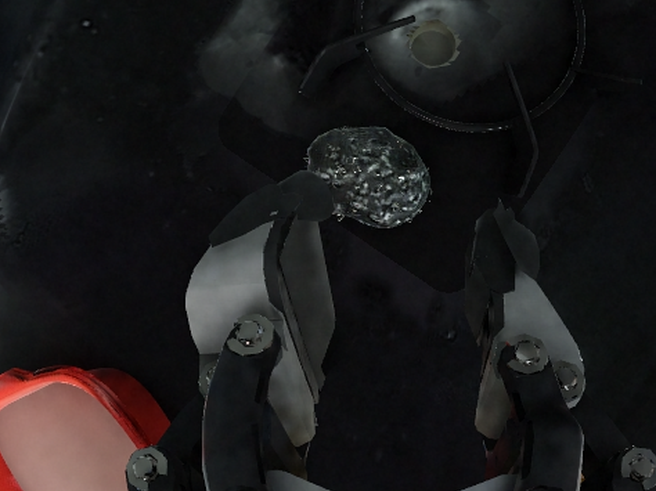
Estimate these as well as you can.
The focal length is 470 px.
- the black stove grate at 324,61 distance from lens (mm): 236
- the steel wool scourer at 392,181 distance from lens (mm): 229
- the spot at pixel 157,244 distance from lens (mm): 262
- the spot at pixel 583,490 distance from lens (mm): 76
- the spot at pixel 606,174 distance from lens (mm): 242
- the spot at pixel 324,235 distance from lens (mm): 281
